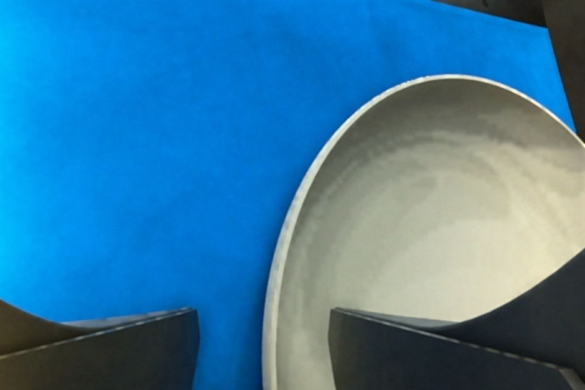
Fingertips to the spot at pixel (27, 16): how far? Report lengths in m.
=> 0.110 m
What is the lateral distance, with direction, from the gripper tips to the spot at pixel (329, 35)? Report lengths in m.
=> 0.026 m to the right
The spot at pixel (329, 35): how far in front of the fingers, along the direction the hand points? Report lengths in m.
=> 0.103 m
